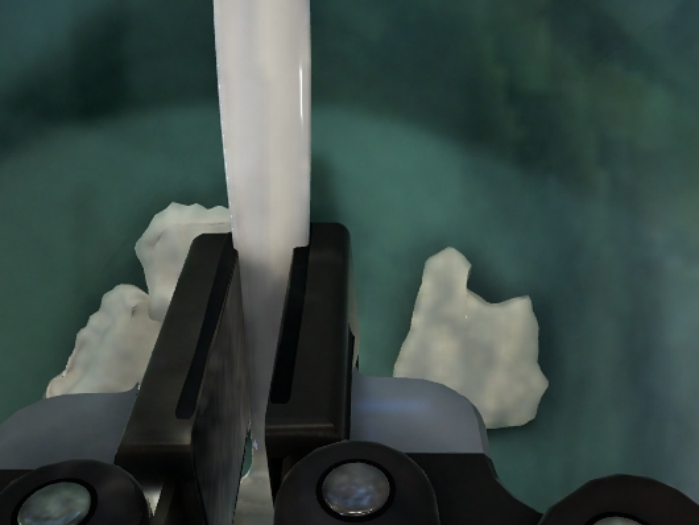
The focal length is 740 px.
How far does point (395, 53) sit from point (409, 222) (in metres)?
0.03

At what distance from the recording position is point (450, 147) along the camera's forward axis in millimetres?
134

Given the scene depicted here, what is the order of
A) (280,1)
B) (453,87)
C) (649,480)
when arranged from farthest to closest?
(453,87), (280,1), (649,480)

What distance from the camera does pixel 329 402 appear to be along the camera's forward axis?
6.4 cm

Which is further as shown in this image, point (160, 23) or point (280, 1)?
point (160, 23)

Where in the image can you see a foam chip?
(445,327)

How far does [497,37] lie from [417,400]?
71 mm

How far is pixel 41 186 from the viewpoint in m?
0.14

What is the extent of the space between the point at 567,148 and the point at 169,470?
0.09m

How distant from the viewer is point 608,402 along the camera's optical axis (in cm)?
13.0

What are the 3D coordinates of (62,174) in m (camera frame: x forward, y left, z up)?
(0.138, 0.053, 0.016)

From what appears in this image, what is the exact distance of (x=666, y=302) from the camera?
0.388 feet

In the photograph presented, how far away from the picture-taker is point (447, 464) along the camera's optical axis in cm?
6.2

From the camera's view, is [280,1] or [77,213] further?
[77,213]

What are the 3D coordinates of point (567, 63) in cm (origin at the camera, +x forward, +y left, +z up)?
(11.2, -3.3, 3.0)

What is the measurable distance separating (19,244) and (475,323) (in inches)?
3.35

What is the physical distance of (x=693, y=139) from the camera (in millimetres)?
102

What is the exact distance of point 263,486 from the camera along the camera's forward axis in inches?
4.26
